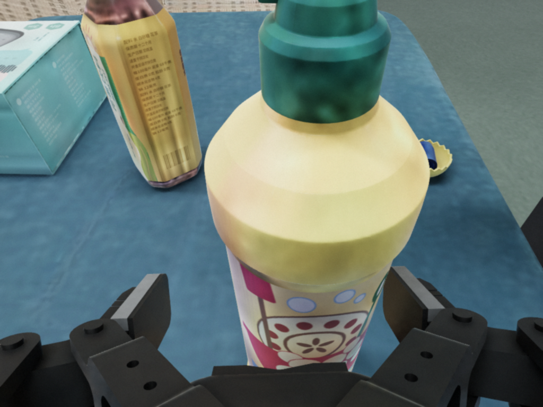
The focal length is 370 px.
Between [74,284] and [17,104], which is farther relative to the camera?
[17,104]

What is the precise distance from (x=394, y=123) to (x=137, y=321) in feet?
0.302

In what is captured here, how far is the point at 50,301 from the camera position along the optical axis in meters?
0.277

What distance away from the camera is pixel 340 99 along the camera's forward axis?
74 millimetres

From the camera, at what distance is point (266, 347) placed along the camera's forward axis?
139 millimetres

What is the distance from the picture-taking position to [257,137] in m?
0.085

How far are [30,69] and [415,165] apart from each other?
38.2cm

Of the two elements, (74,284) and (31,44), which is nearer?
(74,284)

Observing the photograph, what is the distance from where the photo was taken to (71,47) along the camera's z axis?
0.407 m

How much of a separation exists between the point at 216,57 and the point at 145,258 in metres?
0.361

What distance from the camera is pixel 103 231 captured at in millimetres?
323

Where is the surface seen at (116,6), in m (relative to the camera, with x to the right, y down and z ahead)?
(-0.103, -0.131, 0.247)

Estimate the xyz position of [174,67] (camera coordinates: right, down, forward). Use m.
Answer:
(-0.075, -0.105, 0.285)

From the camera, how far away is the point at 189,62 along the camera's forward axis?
1.778ft

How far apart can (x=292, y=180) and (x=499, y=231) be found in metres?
0.298

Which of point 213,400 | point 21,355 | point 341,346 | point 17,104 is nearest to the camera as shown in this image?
point 213,400

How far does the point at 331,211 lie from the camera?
0.262ft
